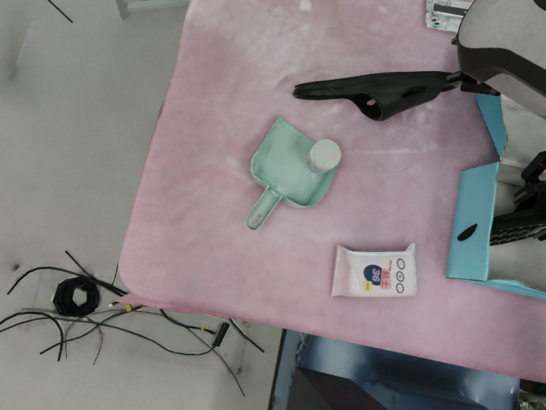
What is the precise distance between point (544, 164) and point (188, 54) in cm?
58.7

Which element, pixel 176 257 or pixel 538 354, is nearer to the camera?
pixel 176 257

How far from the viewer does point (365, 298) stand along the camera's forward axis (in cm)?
73.0

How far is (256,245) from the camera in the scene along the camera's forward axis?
71.1 centimetres

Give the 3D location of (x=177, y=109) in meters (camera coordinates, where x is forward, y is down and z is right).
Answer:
(0.721, -0.162, -0.164)

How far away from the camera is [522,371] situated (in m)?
0.75

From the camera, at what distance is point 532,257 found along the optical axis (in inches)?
30.80

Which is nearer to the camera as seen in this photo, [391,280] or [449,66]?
[391,280]

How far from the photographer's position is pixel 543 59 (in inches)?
12.15

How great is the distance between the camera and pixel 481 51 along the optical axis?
0.37 meters

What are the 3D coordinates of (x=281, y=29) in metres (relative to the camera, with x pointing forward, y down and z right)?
(0.769, -0.317, 0.014)

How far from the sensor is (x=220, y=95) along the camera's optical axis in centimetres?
73.6

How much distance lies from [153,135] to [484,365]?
69.1cm

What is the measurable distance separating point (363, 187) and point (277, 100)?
8.54 inches

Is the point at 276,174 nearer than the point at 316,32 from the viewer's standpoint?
Yes

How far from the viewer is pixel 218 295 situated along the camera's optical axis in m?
0.69

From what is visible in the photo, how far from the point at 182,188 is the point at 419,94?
417 millimetres
